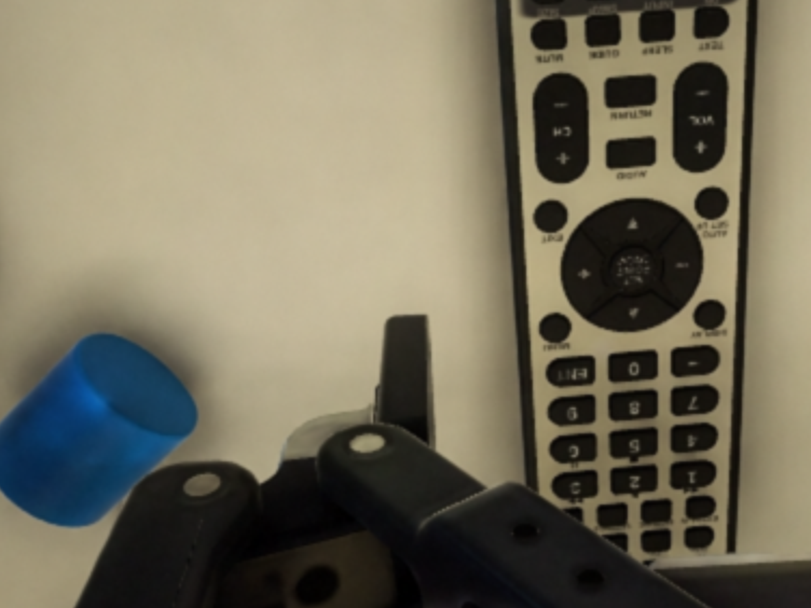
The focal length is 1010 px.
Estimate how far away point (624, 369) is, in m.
0.219
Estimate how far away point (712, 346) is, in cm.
22.0
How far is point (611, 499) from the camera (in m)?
0.235
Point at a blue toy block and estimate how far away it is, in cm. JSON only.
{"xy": [139, 399], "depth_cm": 21.6}
